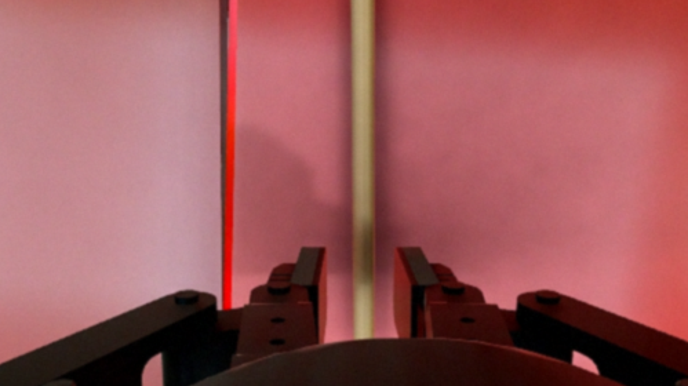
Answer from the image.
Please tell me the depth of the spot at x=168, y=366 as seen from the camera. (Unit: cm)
13.1
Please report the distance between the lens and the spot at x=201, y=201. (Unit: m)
0.543
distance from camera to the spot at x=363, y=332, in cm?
20.4
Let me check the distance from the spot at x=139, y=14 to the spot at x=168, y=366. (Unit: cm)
44.2
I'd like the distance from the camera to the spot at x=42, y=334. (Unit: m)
0.563
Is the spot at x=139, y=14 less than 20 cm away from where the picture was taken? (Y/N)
N.
